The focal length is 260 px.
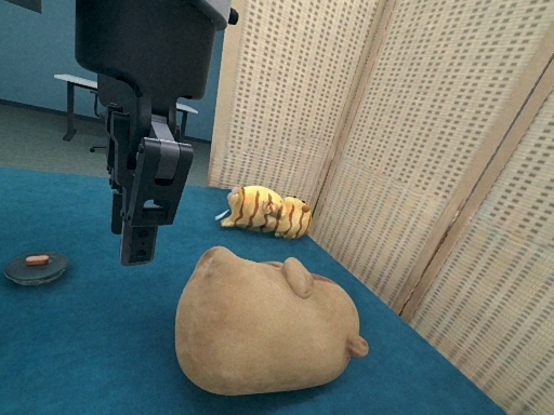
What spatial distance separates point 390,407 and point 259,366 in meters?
0.20

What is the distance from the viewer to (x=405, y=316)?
2.586ft

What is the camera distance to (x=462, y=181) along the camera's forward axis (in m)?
0.68

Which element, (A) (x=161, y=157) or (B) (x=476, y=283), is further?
(B) (x=476, y=283)

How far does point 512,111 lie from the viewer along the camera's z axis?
604mm

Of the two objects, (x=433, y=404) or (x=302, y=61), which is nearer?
(x=433, y=404)

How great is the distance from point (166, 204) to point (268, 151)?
78.1 centimetres

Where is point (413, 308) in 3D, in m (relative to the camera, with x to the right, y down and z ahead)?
(0.408, 0.302, 0.767)

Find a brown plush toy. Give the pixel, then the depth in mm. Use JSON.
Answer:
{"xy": [225, 320], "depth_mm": 212}

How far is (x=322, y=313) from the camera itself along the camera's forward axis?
26.5 cm

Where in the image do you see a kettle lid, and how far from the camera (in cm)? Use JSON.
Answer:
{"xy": [45, 270], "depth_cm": 33.1}

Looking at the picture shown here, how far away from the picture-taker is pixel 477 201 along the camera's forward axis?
650 millimetres

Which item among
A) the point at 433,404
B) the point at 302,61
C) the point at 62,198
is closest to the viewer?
the point at 433,404

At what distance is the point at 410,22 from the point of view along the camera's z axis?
0.82 metres

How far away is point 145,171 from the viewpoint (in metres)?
0.13

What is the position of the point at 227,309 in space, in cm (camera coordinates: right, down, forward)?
(-4.1, 8.6, 21.7)

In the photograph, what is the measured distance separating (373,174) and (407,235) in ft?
0.78

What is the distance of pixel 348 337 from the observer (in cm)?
27.7

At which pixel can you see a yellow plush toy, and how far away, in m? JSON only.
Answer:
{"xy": [255, 206], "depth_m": 0.577}

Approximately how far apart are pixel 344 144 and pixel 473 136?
43.1 centimetres
